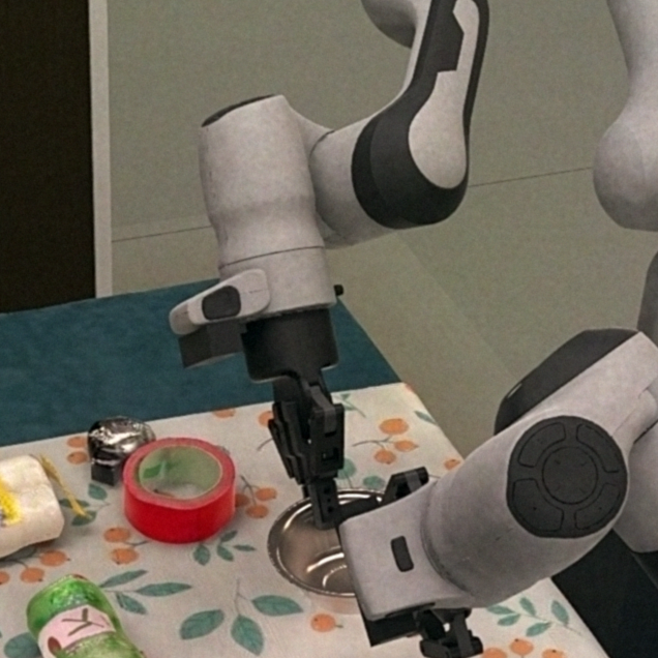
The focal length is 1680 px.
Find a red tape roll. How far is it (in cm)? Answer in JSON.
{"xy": [210, 509], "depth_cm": 152.8}
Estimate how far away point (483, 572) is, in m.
1.004
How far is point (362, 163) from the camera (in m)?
1.330
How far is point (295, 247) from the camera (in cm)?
132.7
